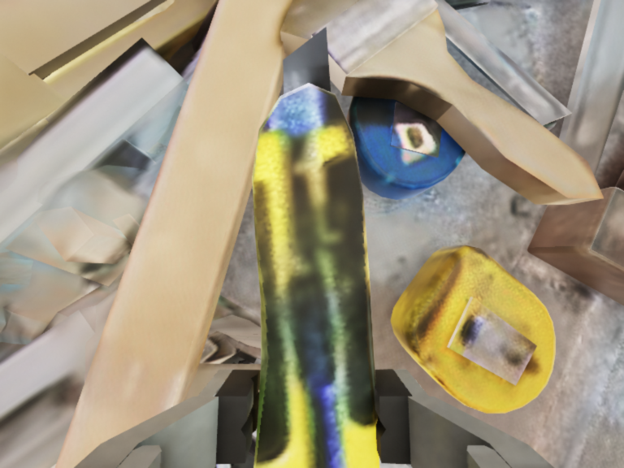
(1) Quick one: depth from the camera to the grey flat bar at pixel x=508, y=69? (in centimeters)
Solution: Approx. 13.7 cm.
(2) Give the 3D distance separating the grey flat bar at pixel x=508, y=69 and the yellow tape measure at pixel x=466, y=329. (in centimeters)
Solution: Approx. 16.8 cm.
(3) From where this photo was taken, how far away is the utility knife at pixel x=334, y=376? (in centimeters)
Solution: Approx. 6.4 cm.
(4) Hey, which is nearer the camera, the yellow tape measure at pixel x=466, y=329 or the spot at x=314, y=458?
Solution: The spot at x=314, y=458.
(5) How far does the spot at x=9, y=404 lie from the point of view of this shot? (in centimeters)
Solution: Approx. 11.3 cm.
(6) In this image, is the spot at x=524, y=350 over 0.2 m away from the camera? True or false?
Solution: False.
